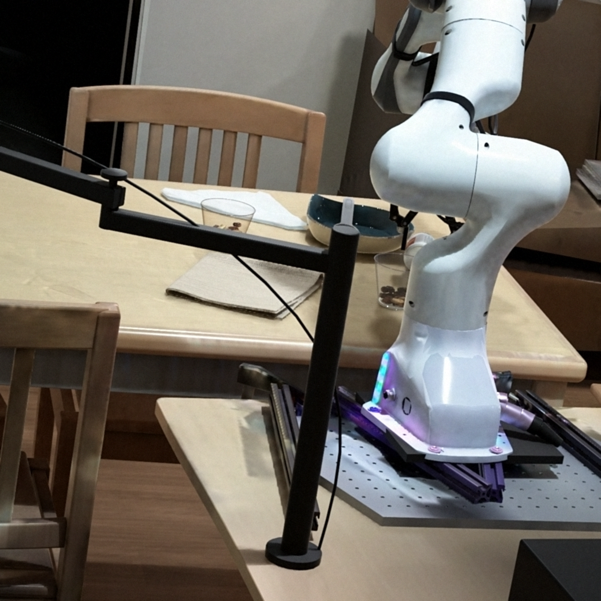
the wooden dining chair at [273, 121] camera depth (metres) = 3.94
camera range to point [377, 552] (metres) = 2.53
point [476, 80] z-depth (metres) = 2.74
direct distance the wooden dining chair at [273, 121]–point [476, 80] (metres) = 1.24
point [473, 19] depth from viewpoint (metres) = 2.76
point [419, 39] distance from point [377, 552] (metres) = 0.92
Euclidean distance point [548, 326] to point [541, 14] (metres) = 0.59
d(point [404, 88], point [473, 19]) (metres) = 0.50
